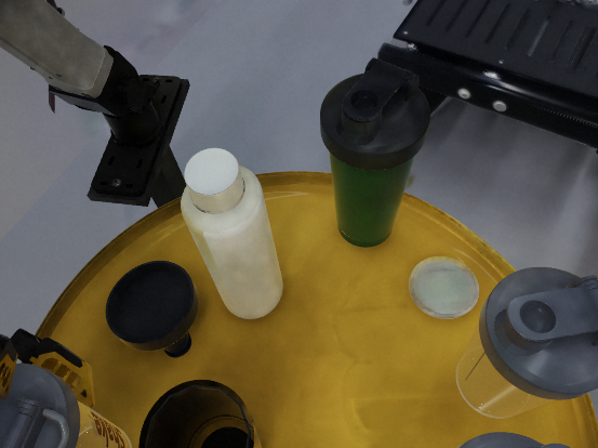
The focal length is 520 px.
[INFO] camera depth of the black shaker lid at [164, 319]: 21.4 in
[INFO] point-to-point distance the dark grey shaker lid at [381, 123]–the spot at [353, 222]: 6.0 in
[INFO] shallower of the clear shaker at [559, 344] and the dark grey shaker lid at [381, 123]: The clear shaker
